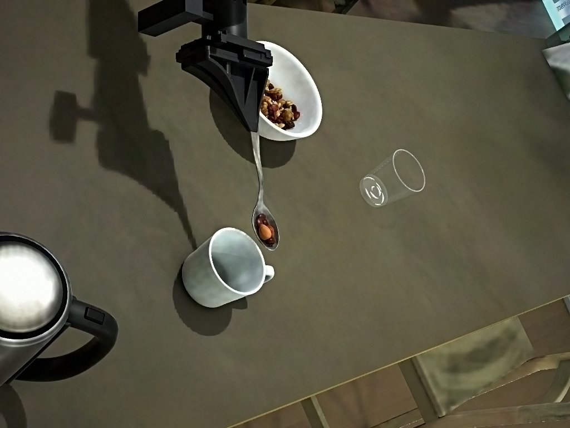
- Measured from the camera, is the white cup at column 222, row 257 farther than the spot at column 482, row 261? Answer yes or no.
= No
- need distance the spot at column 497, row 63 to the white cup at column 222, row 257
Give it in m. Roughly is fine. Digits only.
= 1.1
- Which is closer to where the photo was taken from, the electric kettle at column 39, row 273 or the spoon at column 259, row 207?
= electric kettle
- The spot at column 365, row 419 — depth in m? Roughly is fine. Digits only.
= 2.5
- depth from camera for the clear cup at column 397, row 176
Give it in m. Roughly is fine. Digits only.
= 1.4
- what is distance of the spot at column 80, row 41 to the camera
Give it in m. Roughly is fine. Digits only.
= 1.1
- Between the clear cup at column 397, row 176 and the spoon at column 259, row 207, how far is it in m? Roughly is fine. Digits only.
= 0.4
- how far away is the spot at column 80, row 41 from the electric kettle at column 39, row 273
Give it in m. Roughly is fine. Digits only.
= 0.5
